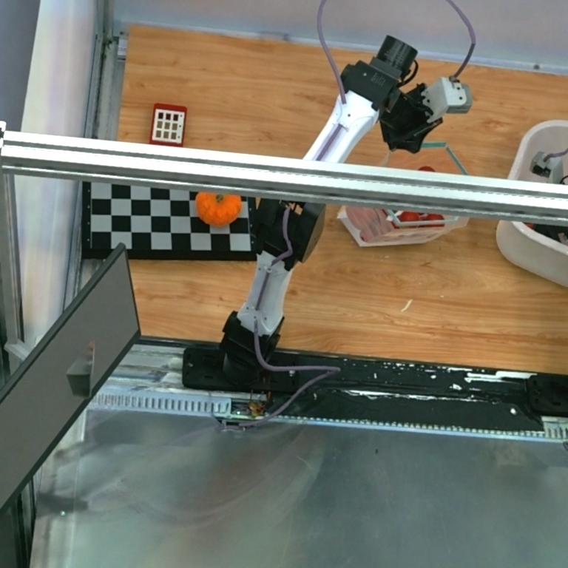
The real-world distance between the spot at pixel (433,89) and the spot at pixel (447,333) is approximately 0.49 metres.
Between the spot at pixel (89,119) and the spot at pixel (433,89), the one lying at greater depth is the spot at pixel (89,119).
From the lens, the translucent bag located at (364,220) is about 2.28 metres away.
